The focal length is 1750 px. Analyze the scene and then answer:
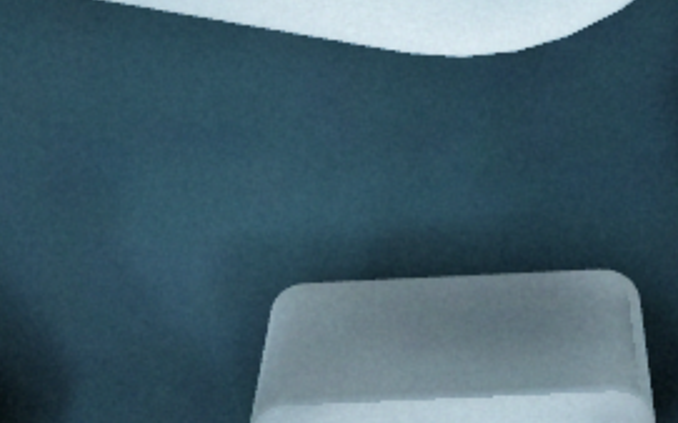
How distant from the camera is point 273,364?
17.5cm

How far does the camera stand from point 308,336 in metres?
0.177

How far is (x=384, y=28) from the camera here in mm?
119

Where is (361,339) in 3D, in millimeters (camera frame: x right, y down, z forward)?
(2, 13, 176)

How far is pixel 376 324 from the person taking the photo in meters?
0.178

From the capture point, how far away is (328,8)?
0.119m

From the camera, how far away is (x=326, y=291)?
18.4 centimetres

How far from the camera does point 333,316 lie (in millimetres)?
180

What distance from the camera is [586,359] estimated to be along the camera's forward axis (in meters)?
0.169

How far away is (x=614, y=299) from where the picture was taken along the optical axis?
0.581 ft
